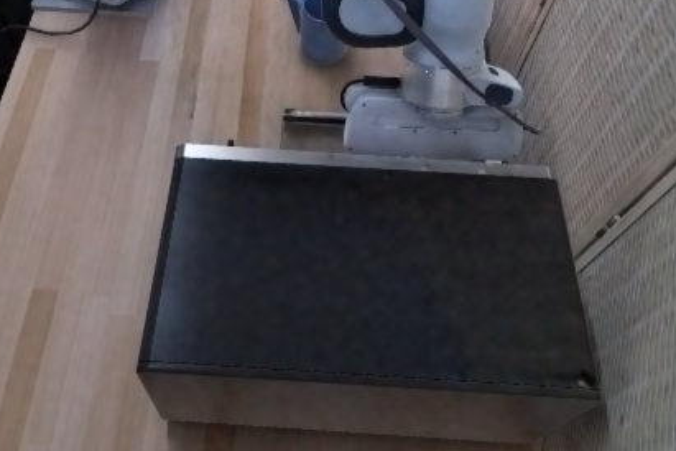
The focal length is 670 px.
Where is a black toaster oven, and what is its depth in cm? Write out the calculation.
Pixel: (464, 280)
Edge pixels: (156, 259), (578, 287)
Apparent size = √((578 − 156)² + (287 − 259)²) = 423 px
Real size ≈ 40.8 cm
Distance = focal length × real size / apparent size = 670 × 40.8 / 423 = 64.6 cm
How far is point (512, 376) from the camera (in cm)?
59.0
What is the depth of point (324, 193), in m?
0.693
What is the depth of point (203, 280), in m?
0.635
